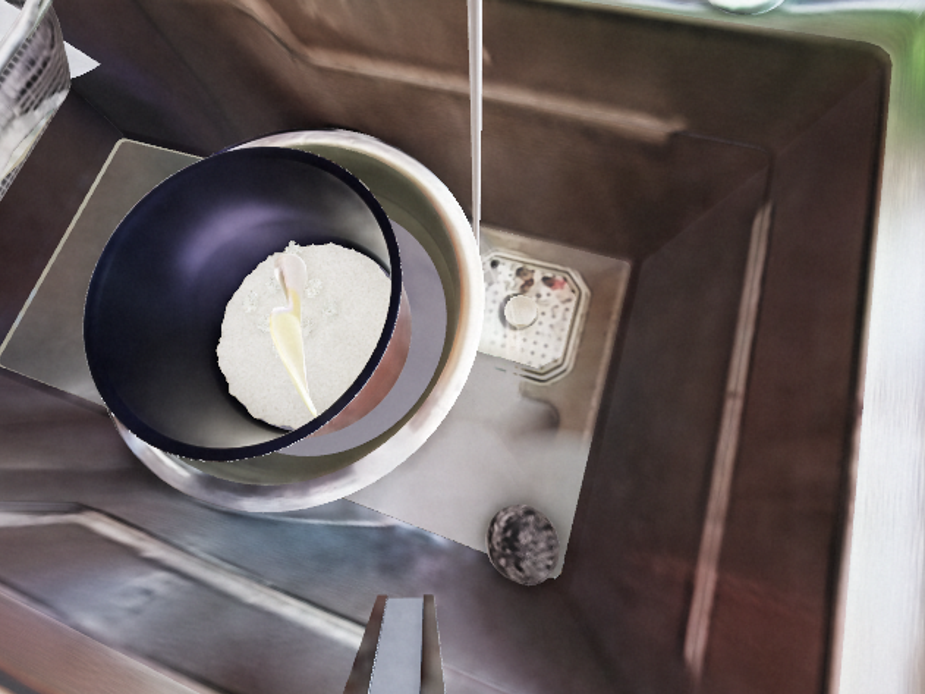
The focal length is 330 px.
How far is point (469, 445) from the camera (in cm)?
33.7
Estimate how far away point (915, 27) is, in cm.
15.6
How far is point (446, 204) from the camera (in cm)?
28.9
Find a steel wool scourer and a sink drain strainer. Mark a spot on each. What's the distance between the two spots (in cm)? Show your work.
Steel wool scourer: pixel (518, 536), depth ~ 28.1 cm
Sink drain strainer: pixel (522, 295), depth ~ 35.4 cm
Difference in the image plane ~ 22.0 cm
Depth difference = 35.4 - 28.1 = 7.3 cm
Straight-line distance = sqrt(difference in the image plane**2 + depth difference**2) = sqrt(22.0**2 + 7.3**2) = 23.2 cm
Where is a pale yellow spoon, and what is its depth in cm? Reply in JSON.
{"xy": [280, 323], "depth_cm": 22.2}
